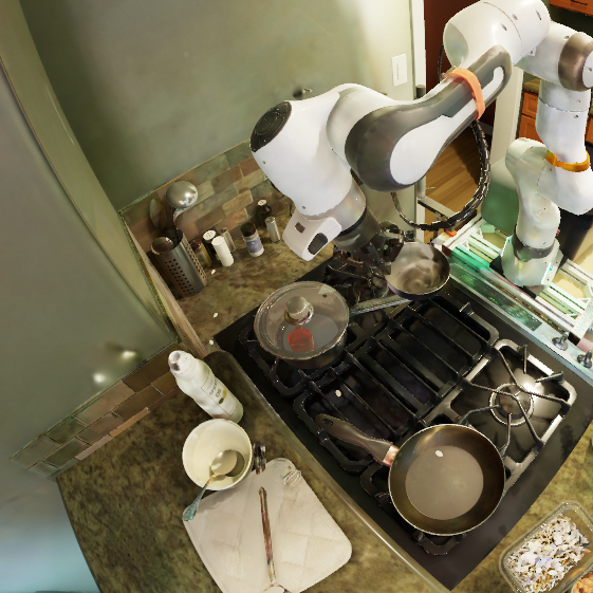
If I'm looking through this camera, how far away is the black pan at x=453, y=480 in mm? Spell it out.
Answer:
five hundred fifty-three millimetres
Would the cookware at x=294, y=336 go between two walls 90 millimetres apart?
Answer:
no
Please determine how far apart the cookware at x=294, y=336 and the small metal bowl at x=410, y=273 are. In mm, please. Spell it out.
Answer:
two hundred fifty millimetres
